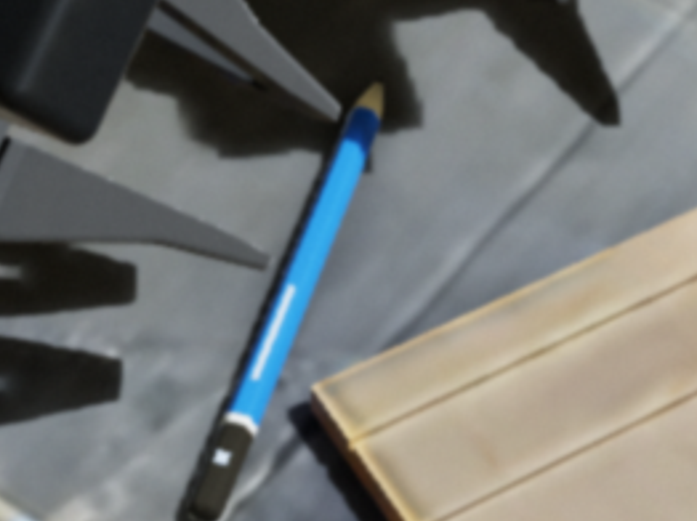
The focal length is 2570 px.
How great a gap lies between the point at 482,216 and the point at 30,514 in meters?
0.13

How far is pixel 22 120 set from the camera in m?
0.41

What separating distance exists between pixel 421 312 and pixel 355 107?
0.192 feet

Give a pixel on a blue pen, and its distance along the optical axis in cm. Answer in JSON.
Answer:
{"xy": [315, 224], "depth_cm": 59.6}

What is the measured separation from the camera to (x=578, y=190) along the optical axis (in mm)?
615

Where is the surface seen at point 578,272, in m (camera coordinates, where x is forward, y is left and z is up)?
(0.588, -0.053, -0.003)

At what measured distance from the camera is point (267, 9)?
647 mm

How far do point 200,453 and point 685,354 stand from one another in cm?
11.0

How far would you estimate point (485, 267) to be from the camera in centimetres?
60.0

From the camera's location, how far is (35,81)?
400 millimetres

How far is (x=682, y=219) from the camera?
59.8 cm

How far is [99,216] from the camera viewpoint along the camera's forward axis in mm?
499

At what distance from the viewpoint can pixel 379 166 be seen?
0.62 m

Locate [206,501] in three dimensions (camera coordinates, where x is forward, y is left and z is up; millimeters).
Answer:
(550, 30, -51)
